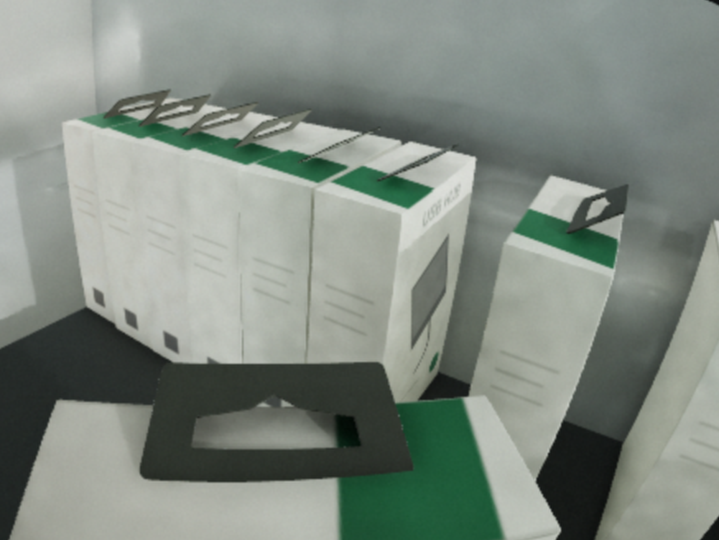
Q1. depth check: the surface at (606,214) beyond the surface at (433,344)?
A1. No.

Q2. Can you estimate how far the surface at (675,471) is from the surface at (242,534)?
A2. 7.6 inches.

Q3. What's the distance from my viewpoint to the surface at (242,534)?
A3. 3.4 inches.

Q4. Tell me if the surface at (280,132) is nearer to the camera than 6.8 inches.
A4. No.

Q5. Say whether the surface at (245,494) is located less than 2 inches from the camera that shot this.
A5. No.

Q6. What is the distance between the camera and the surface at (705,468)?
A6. 7.3 inches.

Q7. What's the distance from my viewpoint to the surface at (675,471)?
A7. 7.7 inches.

